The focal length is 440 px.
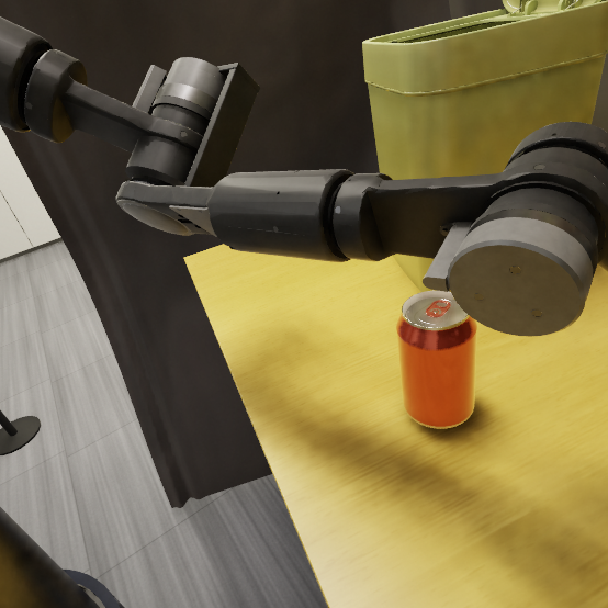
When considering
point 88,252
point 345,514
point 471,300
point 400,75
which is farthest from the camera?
point 88,252

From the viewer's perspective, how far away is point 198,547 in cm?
113.4

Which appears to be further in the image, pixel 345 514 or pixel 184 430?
pixel 184 430

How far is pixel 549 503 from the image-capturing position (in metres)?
0.320

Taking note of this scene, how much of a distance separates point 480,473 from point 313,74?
939mm

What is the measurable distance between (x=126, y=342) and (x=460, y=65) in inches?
40.16

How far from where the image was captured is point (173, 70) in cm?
40.0

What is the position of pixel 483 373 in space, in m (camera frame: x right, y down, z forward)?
(0.180, 0.070, 0.438)

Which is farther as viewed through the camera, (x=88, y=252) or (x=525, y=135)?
(x=88, y=252)

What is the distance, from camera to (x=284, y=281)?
67.3 centimetres

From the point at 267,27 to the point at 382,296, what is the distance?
666 millimetres

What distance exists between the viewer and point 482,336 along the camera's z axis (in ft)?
1.591

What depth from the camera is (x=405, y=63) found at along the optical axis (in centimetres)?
42.4

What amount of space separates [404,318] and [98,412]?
5.281 ft

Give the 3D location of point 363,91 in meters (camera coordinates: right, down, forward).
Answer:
(0.152, -0.538, 1.118)

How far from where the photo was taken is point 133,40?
33.59 inches

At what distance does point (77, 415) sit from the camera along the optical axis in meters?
1.662

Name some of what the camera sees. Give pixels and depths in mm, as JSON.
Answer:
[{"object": "orange pop can", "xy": [445, 397], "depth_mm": 363}]
